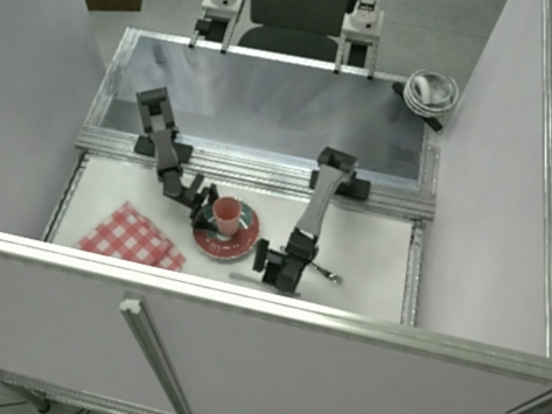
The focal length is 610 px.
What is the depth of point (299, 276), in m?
1.60
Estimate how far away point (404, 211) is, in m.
1.98
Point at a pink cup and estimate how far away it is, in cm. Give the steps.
Position in the image: (232, 209)
Opposite edges: (226, 195), (226, 235)
Span in the image = 235 - 195 = 40 px
True span ≈ 13.0 cm
Distance from the camera = focal length * true span / span in the image = 610 * 13.0 / 40 = 198.2 cm
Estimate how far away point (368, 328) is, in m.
0.85
